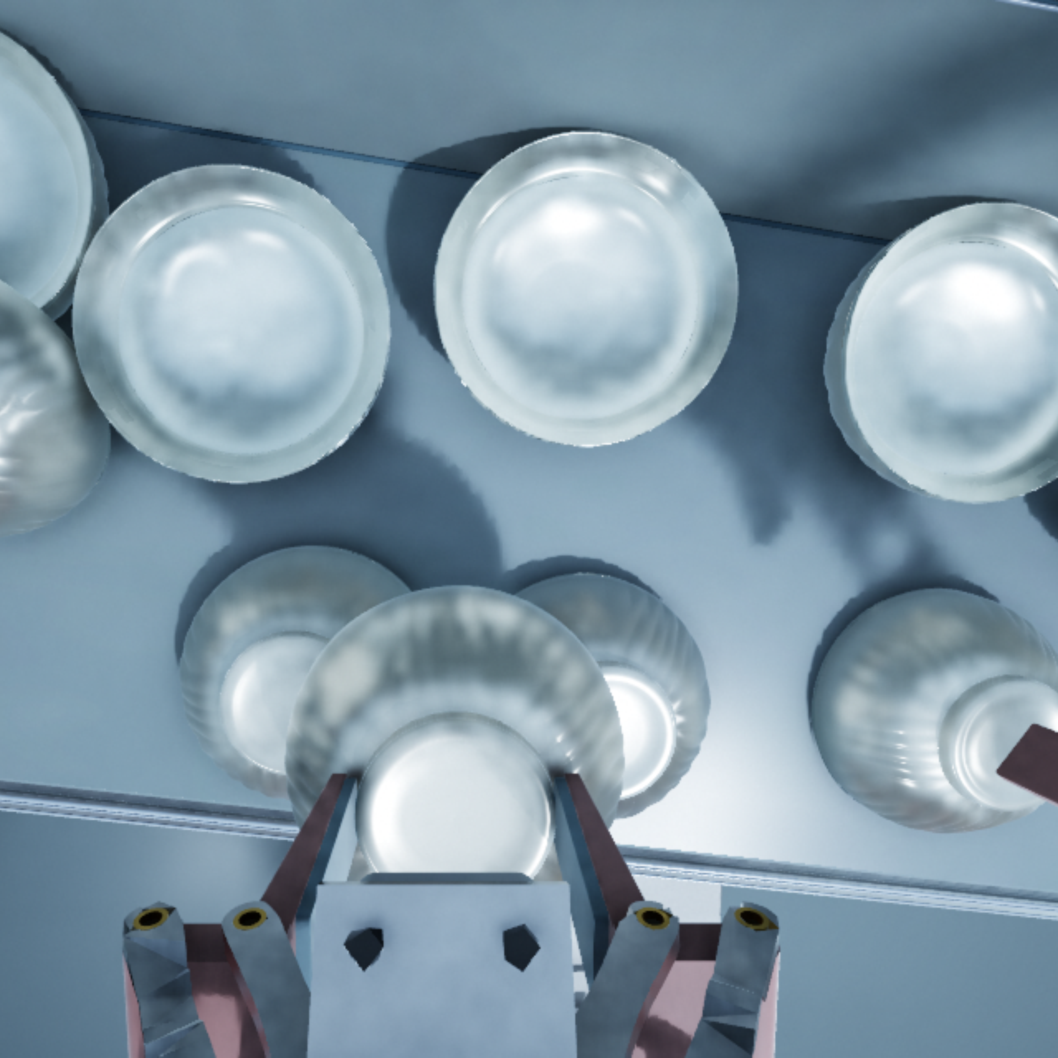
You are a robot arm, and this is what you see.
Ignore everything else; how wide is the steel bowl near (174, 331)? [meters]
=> 0.117 meters
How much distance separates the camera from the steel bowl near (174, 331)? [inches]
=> 10.7 inches
